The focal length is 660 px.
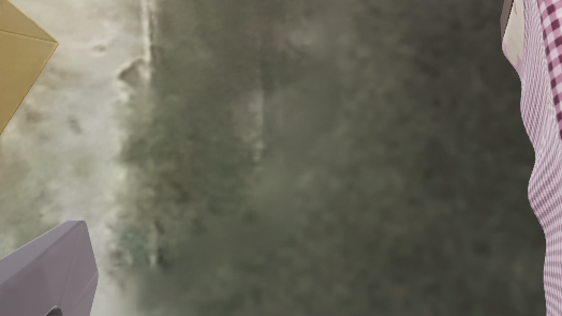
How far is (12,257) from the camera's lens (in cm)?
9.8

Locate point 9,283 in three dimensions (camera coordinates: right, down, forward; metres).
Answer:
(-0.036, 0.016, 0.090)

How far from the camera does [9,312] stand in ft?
0.298

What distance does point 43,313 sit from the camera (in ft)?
0.329

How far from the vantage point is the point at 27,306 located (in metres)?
0.096

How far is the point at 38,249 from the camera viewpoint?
0.331 ft

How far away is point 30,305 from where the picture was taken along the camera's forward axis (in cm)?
9.6

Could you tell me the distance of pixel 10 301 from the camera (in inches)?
3.58

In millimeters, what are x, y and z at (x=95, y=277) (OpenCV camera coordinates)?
(-33, 21, 121)

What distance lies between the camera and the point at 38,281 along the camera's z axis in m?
0.098

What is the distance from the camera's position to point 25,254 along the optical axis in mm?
99

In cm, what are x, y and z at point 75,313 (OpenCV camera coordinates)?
(-3.3, 2.5, 11.2)
